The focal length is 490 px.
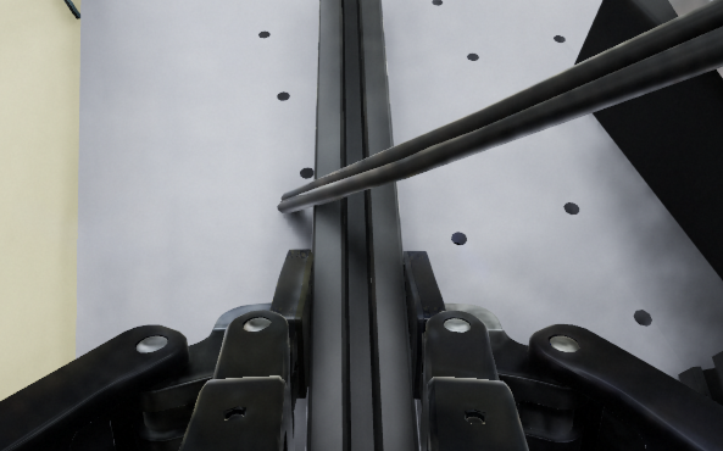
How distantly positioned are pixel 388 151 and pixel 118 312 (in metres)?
0.100

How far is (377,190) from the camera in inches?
5.59

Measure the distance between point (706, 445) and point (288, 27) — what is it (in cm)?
21.5

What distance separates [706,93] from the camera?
142mm

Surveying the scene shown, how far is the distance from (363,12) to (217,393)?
162mm

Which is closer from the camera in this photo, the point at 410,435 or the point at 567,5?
the point at 410,435

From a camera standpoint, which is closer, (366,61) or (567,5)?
(366,61)

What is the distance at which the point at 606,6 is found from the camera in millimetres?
171

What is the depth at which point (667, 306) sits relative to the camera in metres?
0.149

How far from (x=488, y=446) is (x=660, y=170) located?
0.474ft

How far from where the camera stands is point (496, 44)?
0.217 m

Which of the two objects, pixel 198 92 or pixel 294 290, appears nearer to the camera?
pixel 294 290

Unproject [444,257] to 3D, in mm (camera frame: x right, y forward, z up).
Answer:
(27, 158, -11)

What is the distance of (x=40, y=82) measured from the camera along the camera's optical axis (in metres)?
0.223

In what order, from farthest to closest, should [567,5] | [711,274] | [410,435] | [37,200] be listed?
[567,5]
[37,200]
[711,274]
[410,435]

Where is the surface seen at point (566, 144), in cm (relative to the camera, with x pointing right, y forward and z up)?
(7.8, 18.5, 3.1)

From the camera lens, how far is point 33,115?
8.31 inches

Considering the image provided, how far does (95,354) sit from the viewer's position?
8.4 centimetres

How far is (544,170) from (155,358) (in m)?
0.146

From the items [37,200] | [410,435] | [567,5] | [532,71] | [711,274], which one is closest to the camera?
[410,435]

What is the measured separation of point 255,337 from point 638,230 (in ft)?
0.447

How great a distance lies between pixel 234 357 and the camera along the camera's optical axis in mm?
83

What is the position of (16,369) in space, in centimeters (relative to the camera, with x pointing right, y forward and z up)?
(-10.7, 15.1, -4.5)
